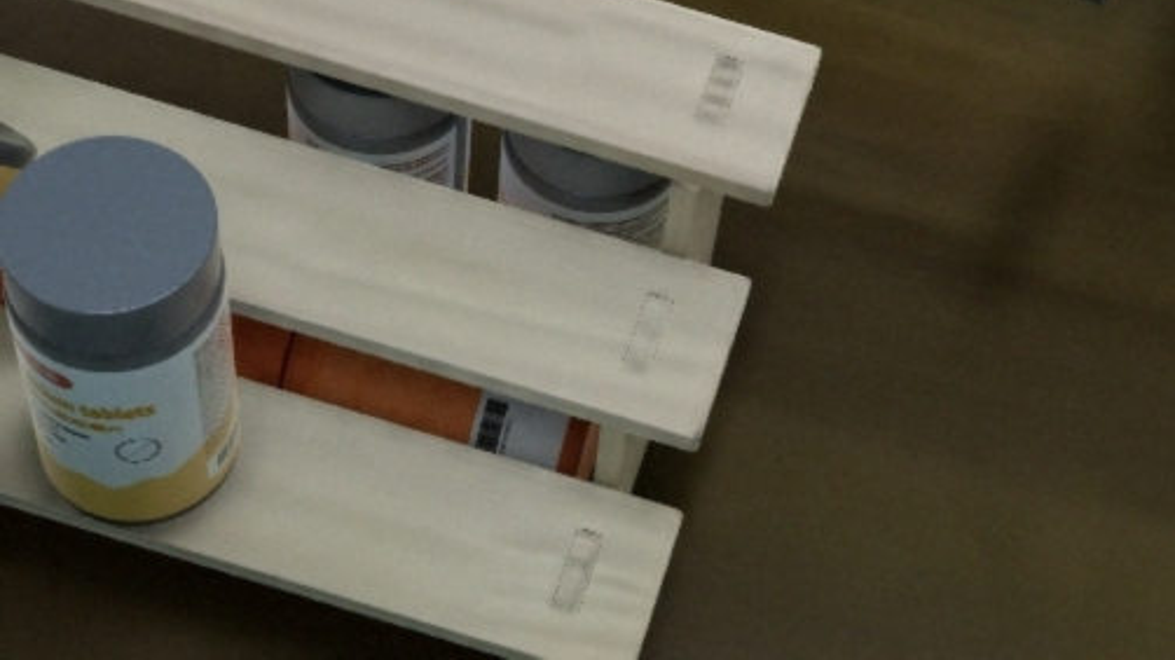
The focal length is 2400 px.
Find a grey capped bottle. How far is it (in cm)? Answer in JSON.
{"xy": [176, 448], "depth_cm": 61.4}
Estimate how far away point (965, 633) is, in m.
0.702
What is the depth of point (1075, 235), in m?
0.794
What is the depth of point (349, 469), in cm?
66.0
